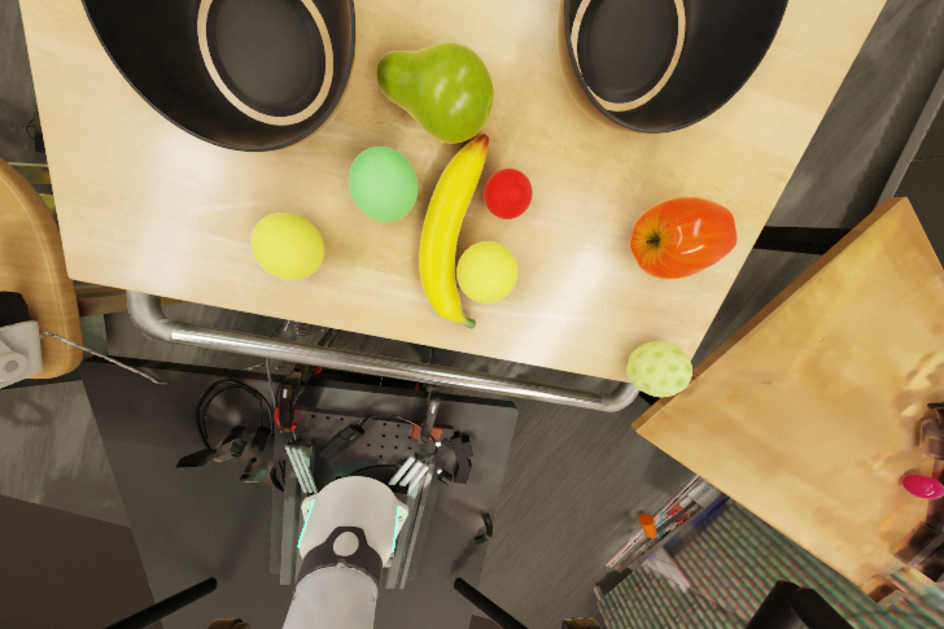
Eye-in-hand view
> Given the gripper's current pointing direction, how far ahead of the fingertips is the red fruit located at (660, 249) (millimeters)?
Around 235 millimeters to go.
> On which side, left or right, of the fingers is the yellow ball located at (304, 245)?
Left.
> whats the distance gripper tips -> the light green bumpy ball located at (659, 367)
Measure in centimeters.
It measures 34.6 centimeters.
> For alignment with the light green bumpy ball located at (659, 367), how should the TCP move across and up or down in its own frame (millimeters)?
The sideways and vertical offset from the gripper's axis to the light green bumpy ball located at (659, 367) is 235 millimeters right and 21 millimeters down.
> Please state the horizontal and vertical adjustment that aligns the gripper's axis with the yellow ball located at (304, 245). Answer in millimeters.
Aligning the claw with the yellow ball located at (304, 245) in the gripper's frame takes 121 millimeters left and 106 millimeters up.
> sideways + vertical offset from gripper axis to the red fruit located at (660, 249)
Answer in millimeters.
To center the red fruit located at (660, 249) on the tool axis, the gripper moves 206 millimeters right and 104 millimeters up.
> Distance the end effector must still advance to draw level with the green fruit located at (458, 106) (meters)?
I'd say 0.195 meters.
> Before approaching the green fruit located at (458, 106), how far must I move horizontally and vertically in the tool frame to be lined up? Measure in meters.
To line the gripper up with the green fruit located at (458, 106) in its own frame, it should move 0.013 meters right and 0.206 meters up.
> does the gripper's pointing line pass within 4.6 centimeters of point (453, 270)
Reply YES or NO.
NO
